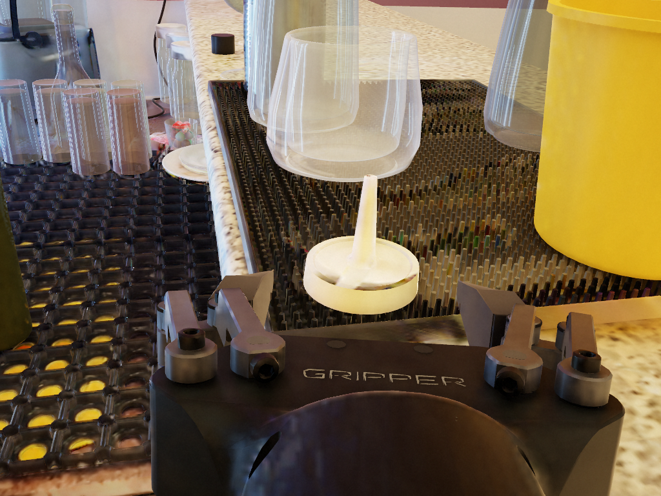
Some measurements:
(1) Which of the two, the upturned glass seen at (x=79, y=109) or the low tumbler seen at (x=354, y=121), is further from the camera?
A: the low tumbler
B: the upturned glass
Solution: B
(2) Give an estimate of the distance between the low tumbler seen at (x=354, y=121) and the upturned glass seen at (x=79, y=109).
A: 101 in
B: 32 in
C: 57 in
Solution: B
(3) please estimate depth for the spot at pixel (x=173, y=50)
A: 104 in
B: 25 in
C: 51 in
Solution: C
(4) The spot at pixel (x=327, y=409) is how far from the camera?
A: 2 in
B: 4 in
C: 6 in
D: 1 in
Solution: B
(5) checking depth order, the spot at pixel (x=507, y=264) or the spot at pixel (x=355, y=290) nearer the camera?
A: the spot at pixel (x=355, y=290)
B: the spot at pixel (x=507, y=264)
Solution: A
